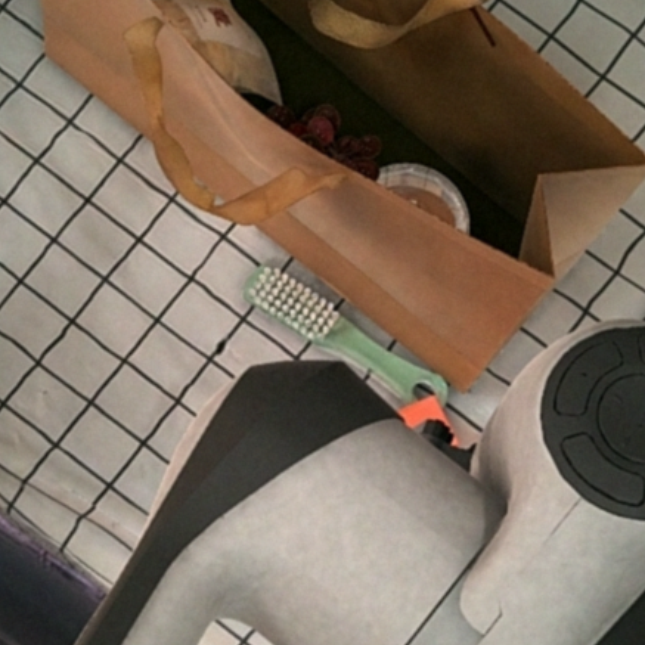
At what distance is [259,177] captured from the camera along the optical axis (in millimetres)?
1221

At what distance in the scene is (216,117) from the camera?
1178 mm

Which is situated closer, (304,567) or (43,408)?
(304,567)

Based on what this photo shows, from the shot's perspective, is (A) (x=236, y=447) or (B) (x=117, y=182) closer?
(A) (x=236, y=447)

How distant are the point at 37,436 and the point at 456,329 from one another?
1.020 feet

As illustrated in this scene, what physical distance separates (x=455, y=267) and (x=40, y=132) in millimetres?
387

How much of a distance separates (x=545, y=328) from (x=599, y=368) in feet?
2.229

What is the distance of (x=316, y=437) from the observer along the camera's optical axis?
63.9cm

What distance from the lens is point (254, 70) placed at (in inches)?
51.05

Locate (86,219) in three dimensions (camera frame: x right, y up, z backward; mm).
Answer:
(-171, 75, -1303)

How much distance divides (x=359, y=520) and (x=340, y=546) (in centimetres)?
1.1

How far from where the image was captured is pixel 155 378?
1280 millimetres

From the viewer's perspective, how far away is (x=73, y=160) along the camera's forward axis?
131.4cm

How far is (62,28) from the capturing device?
1.272 m

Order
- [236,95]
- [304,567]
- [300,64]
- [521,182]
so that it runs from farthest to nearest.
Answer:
[300,64] > [521,182] > [236,95] > [304,567]

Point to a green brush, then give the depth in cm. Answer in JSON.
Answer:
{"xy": [331, 328], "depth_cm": 128.1}

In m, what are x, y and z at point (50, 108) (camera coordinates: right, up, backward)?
(-0.199, 0.157, -1.322)

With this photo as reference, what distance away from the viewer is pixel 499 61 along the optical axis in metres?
1.102
